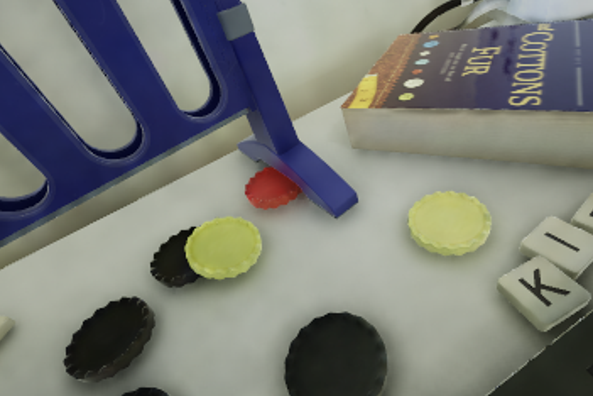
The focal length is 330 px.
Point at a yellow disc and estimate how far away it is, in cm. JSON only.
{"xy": [212, 253], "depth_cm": 14.1}
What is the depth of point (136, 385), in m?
0.116
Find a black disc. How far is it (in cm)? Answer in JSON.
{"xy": [340, 383], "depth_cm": 9.7}
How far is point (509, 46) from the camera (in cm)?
18.2
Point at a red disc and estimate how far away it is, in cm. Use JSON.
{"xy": [281, 188], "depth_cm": 17.2}
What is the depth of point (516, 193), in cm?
14.2
